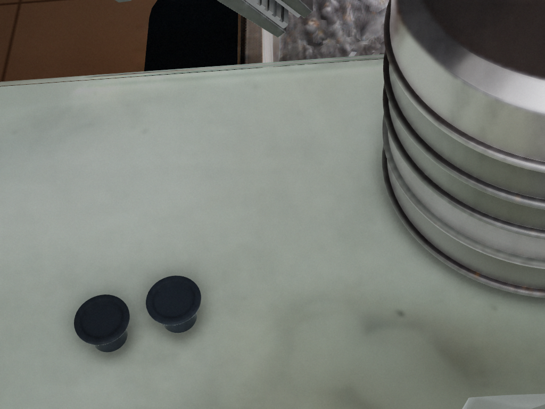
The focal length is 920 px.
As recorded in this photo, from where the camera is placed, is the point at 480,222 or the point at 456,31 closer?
the point at 456,31

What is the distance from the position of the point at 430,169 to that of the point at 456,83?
2.30 inches

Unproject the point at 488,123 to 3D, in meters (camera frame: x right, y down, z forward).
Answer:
(0.080, -0.030, 0.338)

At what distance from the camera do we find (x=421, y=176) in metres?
0.393

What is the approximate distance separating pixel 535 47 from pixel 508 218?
0.077m

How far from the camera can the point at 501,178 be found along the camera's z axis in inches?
14.02

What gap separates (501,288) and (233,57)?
909 mm

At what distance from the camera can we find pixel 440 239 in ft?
1.366

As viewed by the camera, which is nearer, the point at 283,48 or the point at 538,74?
the point at 538,74

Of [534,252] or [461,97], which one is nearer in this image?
[461,97]

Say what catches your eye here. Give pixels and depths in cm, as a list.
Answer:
- black knob (93, 321): 40.3 cm

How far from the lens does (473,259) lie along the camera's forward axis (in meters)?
0.408

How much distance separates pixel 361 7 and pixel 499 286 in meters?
0.240

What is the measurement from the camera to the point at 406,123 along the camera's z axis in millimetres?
385

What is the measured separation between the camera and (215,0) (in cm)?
134.5

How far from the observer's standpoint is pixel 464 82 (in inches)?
13.09

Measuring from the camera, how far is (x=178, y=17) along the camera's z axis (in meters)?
1.331

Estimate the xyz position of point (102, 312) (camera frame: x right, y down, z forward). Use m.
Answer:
(-0.075, 0.048, 0.405)
